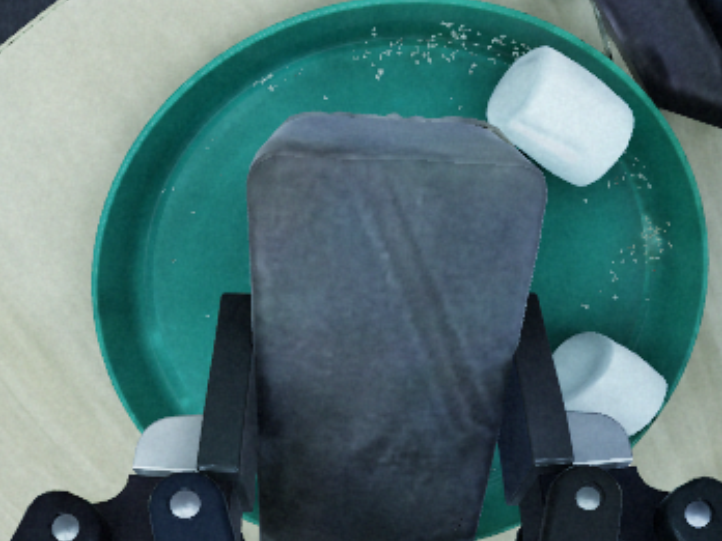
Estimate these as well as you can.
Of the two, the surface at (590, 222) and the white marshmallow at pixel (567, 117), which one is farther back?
The surface at (590, 222).
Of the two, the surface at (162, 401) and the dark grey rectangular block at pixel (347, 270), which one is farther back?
The surface at (162, 401).
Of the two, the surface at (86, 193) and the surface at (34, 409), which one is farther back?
The surface at (34, 409).
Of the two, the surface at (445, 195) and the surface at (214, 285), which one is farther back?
The surface at (214, 285).
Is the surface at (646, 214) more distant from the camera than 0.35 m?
no
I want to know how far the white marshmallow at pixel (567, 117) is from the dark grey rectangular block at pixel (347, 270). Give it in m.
About 0.075 m, straight-line.
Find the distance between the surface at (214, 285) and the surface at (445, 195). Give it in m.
That's roughly 0.110 m.
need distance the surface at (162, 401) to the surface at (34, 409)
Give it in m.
It's about 0.061 m.
